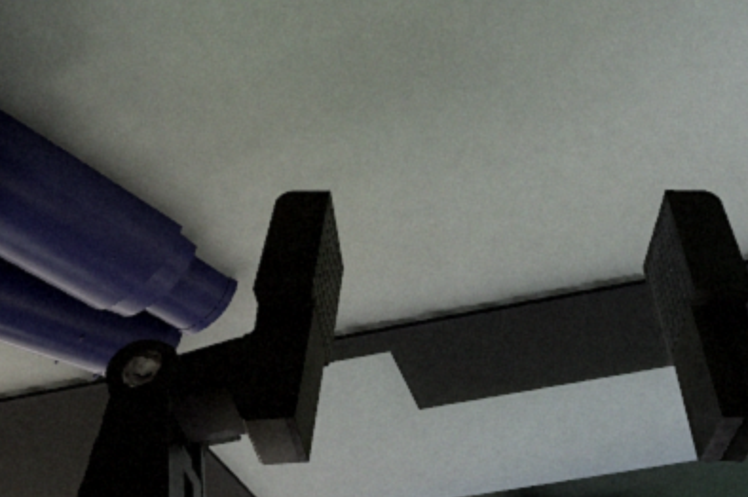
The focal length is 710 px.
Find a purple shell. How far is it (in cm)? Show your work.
Pixel: (133, 247)
Endpoints: (59, 287), (121, 187)
Span in pixels = sqrt((121 - 59)^2 + (287 - 187)^2) = 118 px
Actual span ≈ 3.3 cm
Distance = focal length * actual span / span in pixels = 710 * 3.3 / 118 = 19.9 cm
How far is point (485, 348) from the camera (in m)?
0.252
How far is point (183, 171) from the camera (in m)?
0.195
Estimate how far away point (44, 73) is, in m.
0.172
